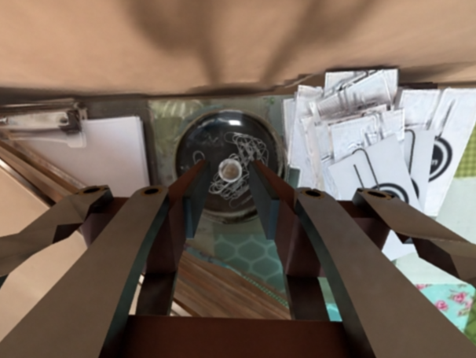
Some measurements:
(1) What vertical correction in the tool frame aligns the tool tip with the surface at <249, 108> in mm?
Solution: 50 millimeters up.
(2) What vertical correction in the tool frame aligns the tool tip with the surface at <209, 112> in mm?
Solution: 44 millimeters up.
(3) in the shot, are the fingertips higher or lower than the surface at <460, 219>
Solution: Higher.
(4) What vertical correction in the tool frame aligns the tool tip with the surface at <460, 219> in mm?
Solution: 49 millimeters down.
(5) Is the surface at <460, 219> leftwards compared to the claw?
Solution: No.
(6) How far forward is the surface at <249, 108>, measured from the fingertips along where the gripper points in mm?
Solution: 32 millimeters.
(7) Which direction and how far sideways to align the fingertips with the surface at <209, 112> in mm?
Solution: 16 millimeters left.
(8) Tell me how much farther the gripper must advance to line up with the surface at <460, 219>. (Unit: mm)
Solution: 16 millimeters.
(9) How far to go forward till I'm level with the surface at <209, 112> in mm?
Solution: 10 millimeters.
